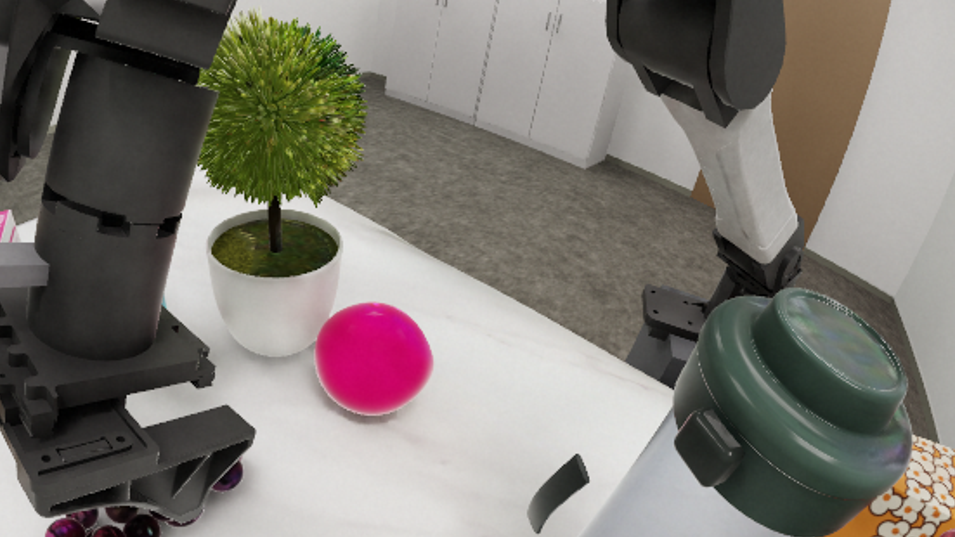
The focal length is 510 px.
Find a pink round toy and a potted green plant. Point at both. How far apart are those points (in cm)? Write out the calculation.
Pink round toy: at (354, 362), depth ≈ 28.8 cm
Potted green plant: at (304, 87), depth ≈ 25.7 cm
Offset in the image plane ≈ 15.4 cm
Depth offset = 28.8 - 25.7 = 3.1 cm
Total distance = √(offset in the image plane² + depth offset²) = √(15.4² + 3.1²) = 15.7 cm
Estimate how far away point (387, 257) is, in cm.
50.3
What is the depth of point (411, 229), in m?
2.098
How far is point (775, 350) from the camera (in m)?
0.103
